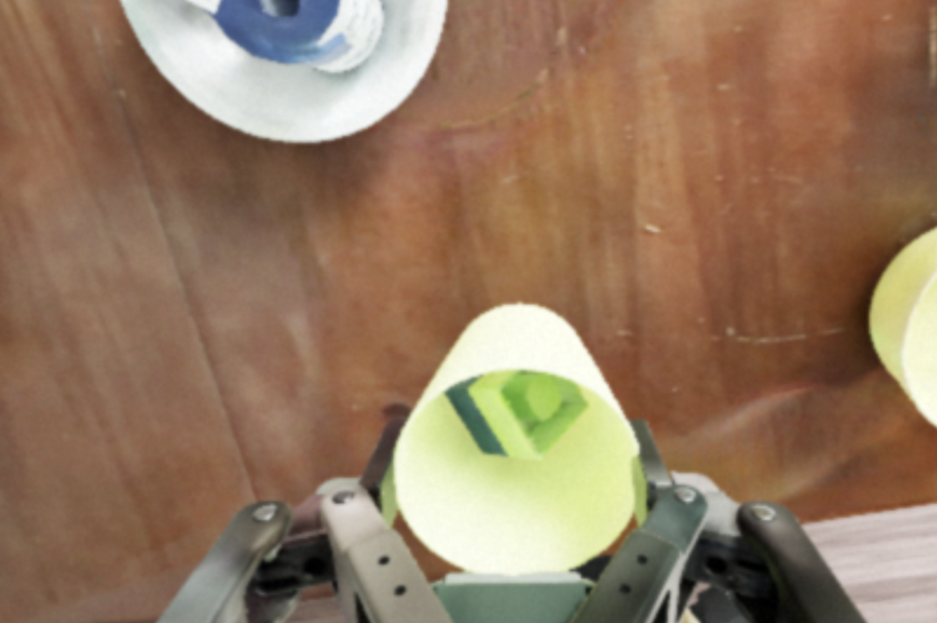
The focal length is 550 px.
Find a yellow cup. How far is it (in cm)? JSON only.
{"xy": [493, 537], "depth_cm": 19.1}
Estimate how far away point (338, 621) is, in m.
1.305
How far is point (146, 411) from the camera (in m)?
0.315
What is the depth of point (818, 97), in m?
0.277
